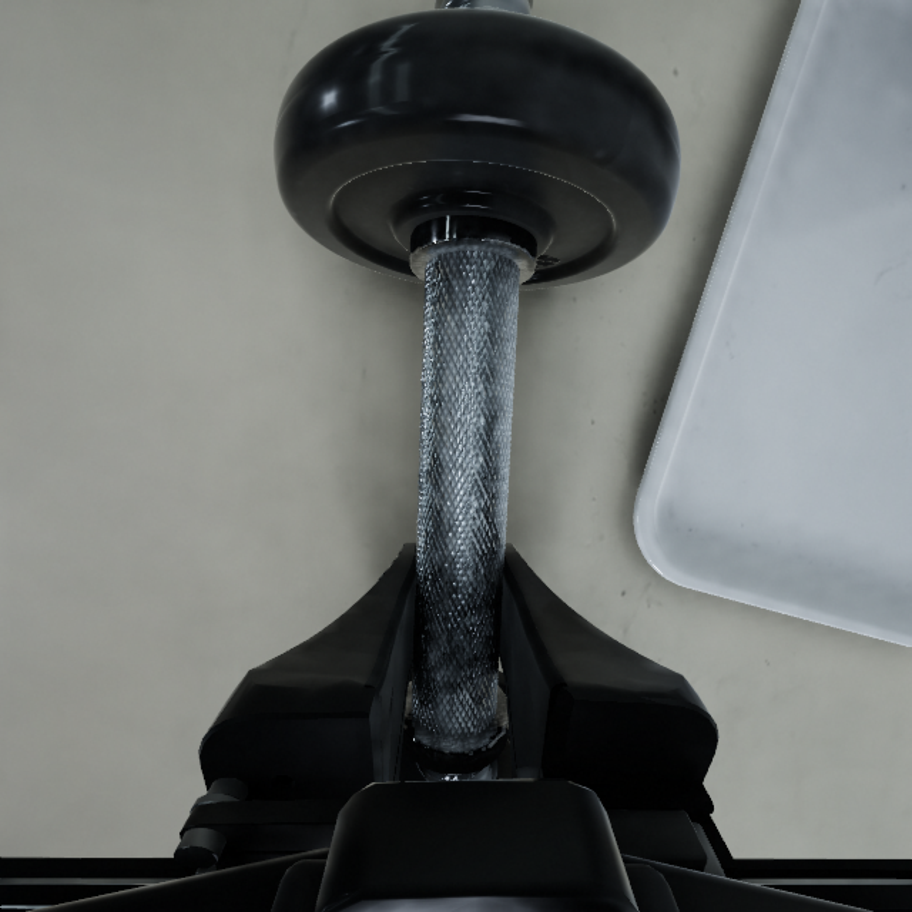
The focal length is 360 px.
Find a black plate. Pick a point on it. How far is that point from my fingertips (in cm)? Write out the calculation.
Where the fingertips would meet: at (458, 569), depth ~ 12.2 cm
Black plate: at (577, 157), depth ~ 5.8 cm
Ahead = object depth - fingertip depth = 5.8 - 12.2 = -6.4 cm
Right of the fingertips ~ 1.9 cm
Down from the fingertips ~ -8.5 cm
Straight-line distance = sqrt(ahead**2 + right**2 + down**2) = sqrt((-6.4)**2 + 1.9**2 + (-8.5)**2) = 10.8 cm
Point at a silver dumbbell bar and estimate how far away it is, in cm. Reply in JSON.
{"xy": [456, 277], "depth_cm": 8.6}
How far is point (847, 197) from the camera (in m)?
0.15
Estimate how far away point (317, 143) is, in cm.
6.1
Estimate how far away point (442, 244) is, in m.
0.08
